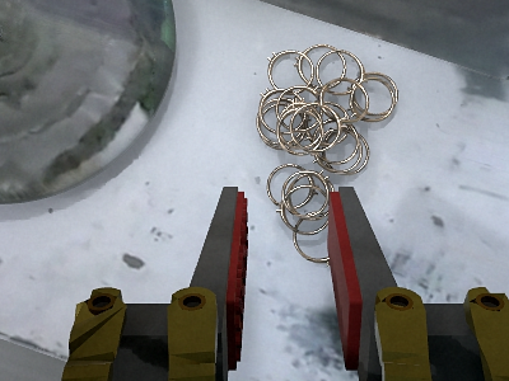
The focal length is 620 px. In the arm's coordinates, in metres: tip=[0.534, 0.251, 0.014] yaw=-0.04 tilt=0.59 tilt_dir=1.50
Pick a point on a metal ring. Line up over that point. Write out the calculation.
Metal ring: at (285, 113)
Where the gripper would land: (282, 230)
Error right in the image ≈ 0.000 m
Error up in the image ≈ 0.044 m
Image right, in the arm's axes = (cos(yaw), sin(yaw)) = (cos(-0.04), sin(-0.04)) = (0.999, -0.040)
Image up, in the arm's axes = (-sin(yaw), cos(yaw)) = (0.040, 0.999)
Move = error right × image right + error up × image up = 0.000 × (0.999, -0.040) + 0.044 × (0.040, 0.999) = (0.002, 0.044) m
Target = tip + move = (0.534, 0.251) + (0.002, 0.044) = (0.536, 0.295) m
Distance to move = √(0.002² + 0.044²) = 0.044 m
Lined up already (within 0.02 m)? 0.044 ≥ 0.02, so no
